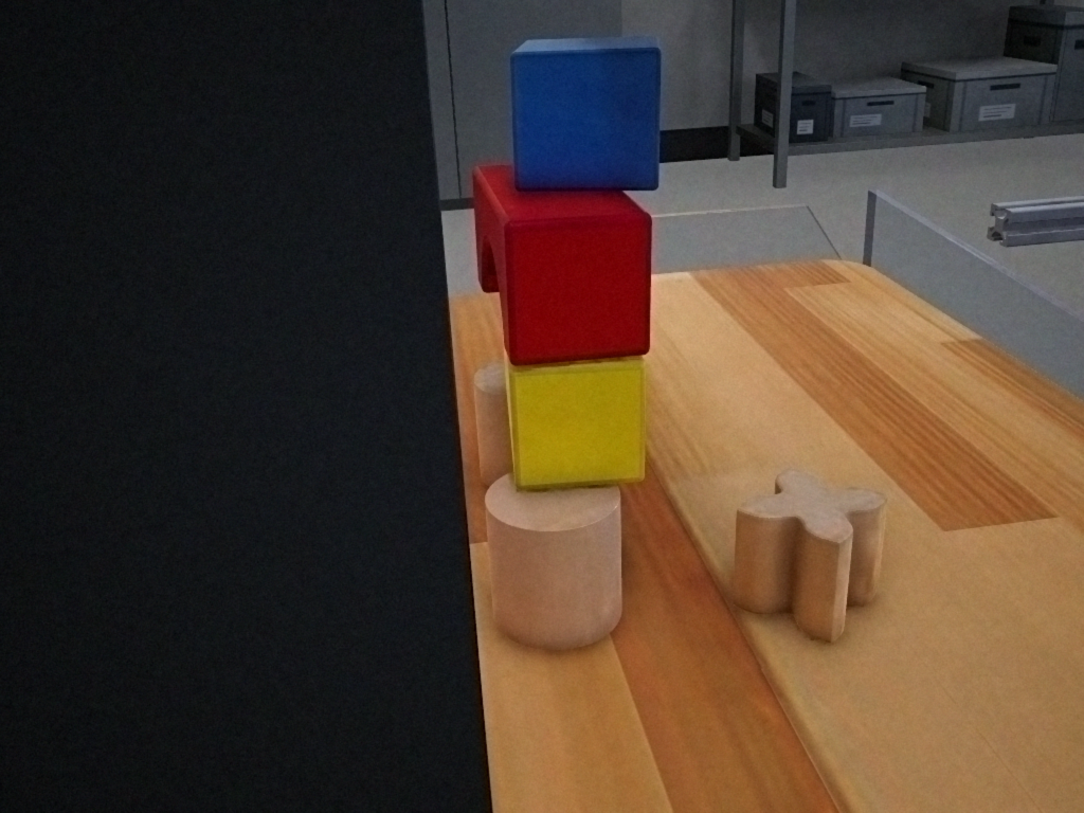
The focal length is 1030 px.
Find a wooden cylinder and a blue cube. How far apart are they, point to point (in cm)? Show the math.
Wooden cylinder: at (548, 545), depth ≈ 20.9 cm
Blue cube: at (596, 133), depth ≈ 21.5 cm
Difference across the image ≈ 8.5 cm
Depth difference = 21.5 - 20.9 = 0.6 cm
Total distance = √(difference across the image² + depth difference²) = √(8.5² + 0.6²) = 8.5 cm
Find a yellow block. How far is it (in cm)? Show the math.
Pixel: (599, 423)
Edge pixels: (509, 418), (645, 418)
Span in pixels = 645 - 509 = 136 px
Actual span ≈ 2.9 cm
Depth = focal length × actual span / span in pixels = 1030 × 2.9 / 136 = 22.0 cm
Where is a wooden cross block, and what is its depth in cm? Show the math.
Pixel: (796, 550)
Edge pixels: (735, 534), (879, 574)
Span in pixels = √((879 - 735)² + (574 - 534)²) = 149 px
Actual span ≈ 3.4 cm
Depth = focal length × actual span / span in pixels = 1030 × 3.4 / 149 = 23.5 cm
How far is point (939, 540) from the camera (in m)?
0.253
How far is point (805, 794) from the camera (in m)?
0.181
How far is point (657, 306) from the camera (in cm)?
41.8
